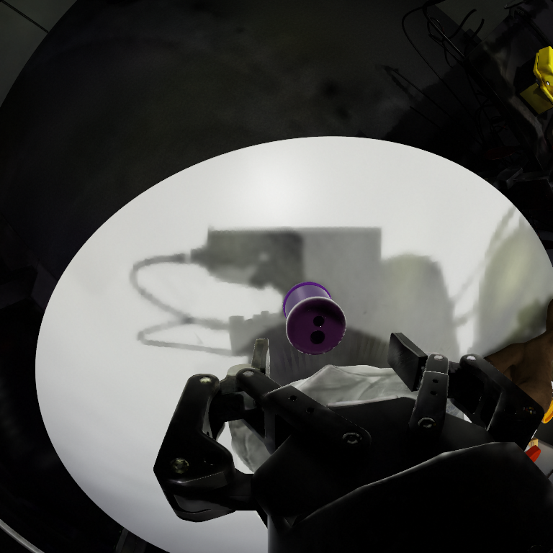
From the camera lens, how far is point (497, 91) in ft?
0.62

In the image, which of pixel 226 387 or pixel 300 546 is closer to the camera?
pixel 300 546

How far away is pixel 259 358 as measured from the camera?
0.13m

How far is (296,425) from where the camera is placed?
0.256 ft

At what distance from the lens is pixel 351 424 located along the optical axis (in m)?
0.07

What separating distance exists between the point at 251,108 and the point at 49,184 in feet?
3.20

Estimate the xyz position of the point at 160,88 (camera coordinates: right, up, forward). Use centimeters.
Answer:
(-46.2, 74.5, 81.4)

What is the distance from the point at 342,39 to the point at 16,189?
169.6 centimetres

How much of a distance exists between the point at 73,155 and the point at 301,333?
125.5 centimetres

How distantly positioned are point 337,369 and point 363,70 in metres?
1.13

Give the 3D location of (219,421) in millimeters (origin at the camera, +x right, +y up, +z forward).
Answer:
(-25, -64, 104)

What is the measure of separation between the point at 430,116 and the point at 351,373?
45.32 inches

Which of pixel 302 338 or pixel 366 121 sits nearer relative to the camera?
pixel 302 338

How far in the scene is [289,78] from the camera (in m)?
0.82

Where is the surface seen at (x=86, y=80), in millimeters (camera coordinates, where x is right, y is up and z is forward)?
(-868, 898, 773)

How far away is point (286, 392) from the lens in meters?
0.09

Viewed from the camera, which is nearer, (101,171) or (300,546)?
(300,546)

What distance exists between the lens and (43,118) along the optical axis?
0.80m

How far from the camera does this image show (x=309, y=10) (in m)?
0.74

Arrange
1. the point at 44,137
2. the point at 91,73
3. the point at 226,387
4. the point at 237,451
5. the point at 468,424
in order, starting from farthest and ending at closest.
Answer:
the point at 44,137 → the point at 91,73 → the point at 237,451 → the point at 226,387 → the point at 468,424

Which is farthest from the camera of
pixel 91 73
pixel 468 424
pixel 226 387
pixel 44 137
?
pixel 44 137

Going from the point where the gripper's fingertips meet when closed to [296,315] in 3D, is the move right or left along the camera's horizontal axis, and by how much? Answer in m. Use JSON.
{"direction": "left", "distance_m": 0.020}

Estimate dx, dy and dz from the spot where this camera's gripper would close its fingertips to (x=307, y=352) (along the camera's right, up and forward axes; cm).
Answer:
(-1.0, -1.4, 2.7)

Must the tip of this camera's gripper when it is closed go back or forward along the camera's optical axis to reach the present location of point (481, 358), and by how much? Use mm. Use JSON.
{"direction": "back", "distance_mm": 64}

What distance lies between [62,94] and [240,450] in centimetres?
153.5

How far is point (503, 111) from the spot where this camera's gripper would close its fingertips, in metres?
0.35

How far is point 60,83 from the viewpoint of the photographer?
760 mm
